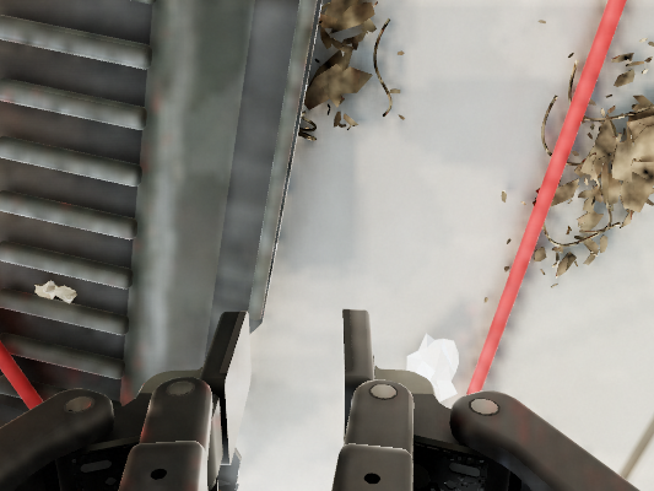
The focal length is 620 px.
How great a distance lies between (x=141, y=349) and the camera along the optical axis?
21.2 centimetres

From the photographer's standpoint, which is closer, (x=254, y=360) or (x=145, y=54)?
(x=145, y=54)

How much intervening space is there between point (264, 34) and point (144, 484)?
0.425 ft

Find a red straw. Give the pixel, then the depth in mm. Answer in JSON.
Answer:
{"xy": [511, 285], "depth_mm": 229}

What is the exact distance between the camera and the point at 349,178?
22.7cm

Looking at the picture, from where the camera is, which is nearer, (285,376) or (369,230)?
(369,230)

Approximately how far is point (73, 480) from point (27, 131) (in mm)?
123

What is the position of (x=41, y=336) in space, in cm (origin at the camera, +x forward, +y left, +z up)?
(22.1, 10.4, -3.3)

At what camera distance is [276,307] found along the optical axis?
24.9 cm

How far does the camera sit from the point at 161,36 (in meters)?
0.18

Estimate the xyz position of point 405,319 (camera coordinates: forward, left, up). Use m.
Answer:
(0.245, -0.031, -0.029)

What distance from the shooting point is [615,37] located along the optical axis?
20.0cm

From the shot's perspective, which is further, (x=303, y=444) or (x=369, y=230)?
(x=303, y=444)

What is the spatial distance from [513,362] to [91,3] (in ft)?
0.65

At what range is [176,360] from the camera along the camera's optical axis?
0.21 metres

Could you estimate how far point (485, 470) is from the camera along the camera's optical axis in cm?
11.2

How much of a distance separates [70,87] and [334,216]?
0.330 ft

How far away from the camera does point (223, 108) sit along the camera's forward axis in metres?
0.18
